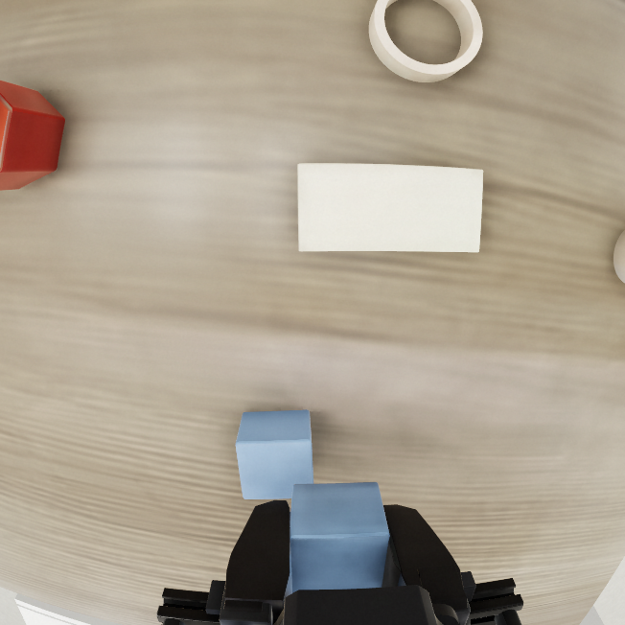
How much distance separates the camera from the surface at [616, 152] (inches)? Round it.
6
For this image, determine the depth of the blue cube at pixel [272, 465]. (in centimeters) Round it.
17
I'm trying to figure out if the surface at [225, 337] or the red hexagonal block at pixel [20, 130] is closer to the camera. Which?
red hexagonal block at pixel [20, 130]
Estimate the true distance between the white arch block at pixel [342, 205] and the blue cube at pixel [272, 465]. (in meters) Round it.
0.10
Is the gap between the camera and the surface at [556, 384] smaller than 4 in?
no
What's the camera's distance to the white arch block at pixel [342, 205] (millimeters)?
141
